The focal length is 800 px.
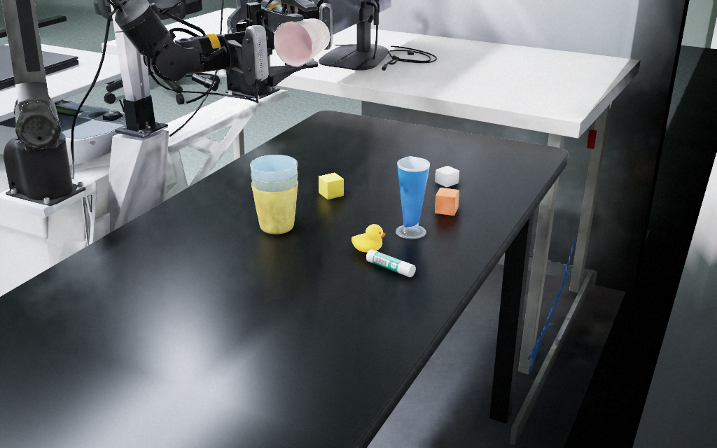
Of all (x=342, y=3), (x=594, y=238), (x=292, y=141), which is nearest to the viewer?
(x=292, y=141)

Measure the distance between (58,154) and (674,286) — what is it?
6.372 feet

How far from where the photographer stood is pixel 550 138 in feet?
5.885

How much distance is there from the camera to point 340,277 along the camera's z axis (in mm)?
1198

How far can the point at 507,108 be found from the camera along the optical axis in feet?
5.855

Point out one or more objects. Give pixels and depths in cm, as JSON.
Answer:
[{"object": "pink cup", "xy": [304, 39], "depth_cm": 140.9}, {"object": "orange block", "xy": [449, 199], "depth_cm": 137.6}, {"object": "light blue cup", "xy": [281, 166], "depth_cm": 132.8}, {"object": "yellow block", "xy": [336, 186], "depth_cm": 144.5}, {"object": "yellow cup", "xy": [279, 215], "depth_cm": 129.7}]

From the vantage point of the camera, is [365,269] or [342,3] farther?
[342,3]

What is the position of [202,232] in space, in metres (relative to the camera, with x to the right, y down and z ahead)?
(-0.260, 0.015, 1.329)

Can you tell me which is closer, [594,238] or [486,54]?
[486,54]

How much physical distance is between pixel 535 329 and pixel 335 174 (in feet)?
2.707

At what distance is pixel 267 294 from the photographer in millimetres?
1154

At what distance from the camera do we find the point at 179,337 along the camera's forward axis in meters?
1.057

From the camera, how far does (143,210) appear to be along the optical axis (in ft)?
5.345

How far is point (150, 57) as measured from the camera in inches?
47.93

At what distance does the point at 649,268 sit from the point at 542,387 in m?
0.782

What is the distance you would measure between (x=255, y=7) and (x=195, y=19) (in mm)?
1410

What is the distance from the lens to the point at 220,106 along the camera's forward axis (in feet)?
5.655

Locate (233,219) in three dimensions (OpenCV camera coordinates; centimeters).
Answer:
(-21.6, -0.8, 137.4)
